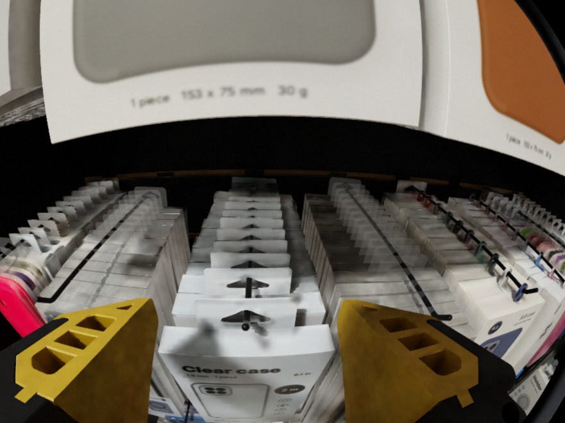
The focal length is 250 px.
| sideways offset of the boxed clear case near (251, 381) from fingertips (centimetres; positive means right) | 0.2 |
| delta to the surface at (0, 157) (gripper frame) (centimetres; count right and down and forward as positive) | [-27.0, -5.8, 11.6] |
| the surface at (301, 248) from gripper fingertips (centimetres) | 11.3 |
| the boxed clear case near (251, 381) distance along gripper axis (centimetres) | 0.6 |
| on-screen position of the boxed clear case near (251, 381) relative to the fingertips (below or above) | below |
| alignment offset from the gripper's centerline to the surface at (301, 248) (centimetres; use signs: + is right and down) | [4.2, 3.5] |
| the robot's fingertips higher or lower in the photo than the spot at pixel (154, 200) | lower |
